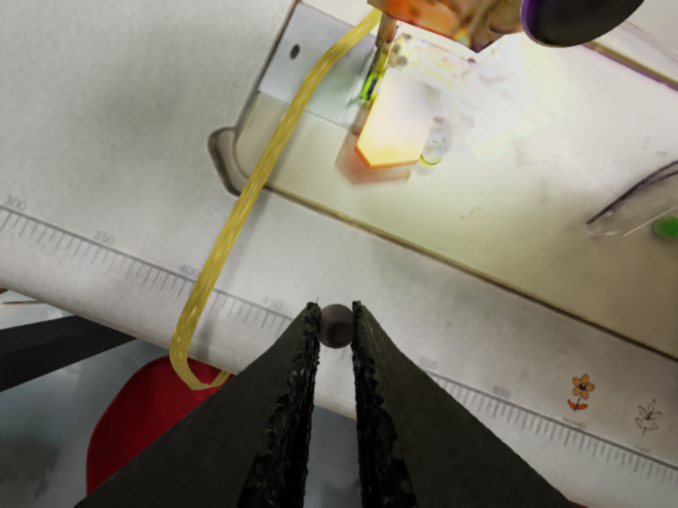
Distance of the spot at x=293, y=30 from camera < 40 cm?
Yes
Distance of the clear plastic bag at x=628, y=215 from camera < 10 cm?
No
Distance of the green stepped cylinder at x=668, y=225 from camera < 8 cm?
No
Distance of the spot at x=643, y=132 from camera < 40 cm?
Yes
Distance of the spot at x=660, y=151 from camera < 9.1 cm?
No
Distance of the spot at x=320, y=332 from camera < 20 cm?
Yes
